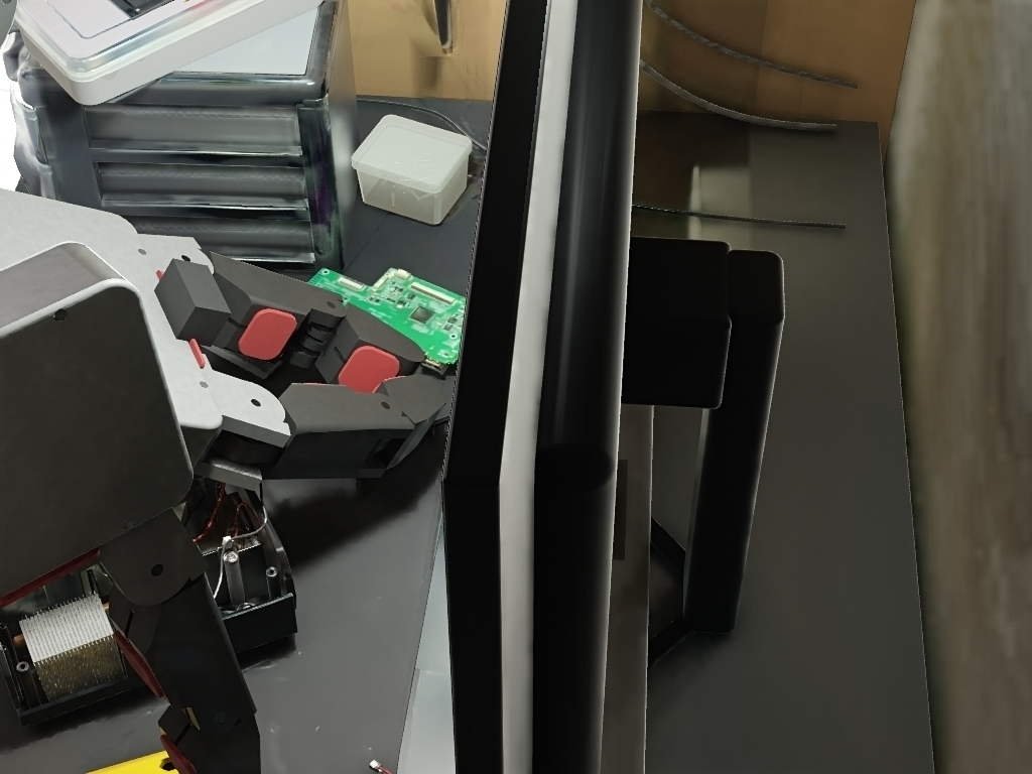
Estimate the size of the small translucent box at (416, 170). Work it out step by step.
Actual span ≈ 8.3 cm
Edges: (355, 152), (466, 185)
Span in pixels = sqrt((466 - 355)^2 + (185 - 152)^2) = 116 px
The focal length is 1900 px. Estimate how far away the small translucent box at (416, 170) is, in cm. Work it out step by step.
Depth = focal length * actual span / span in pixels = 1900 * 8.3 / 116 = 135.9 cm
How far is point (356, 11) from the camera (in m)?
1.334
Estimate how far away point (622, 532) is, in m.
1.026
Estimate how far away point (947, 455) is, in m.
1.077
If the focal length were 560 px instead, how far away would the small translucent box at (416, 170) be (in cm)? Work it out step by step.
Depth = focal length * actual span / span in pixels = 560 * 8.3 / 116 = 40.1 cm
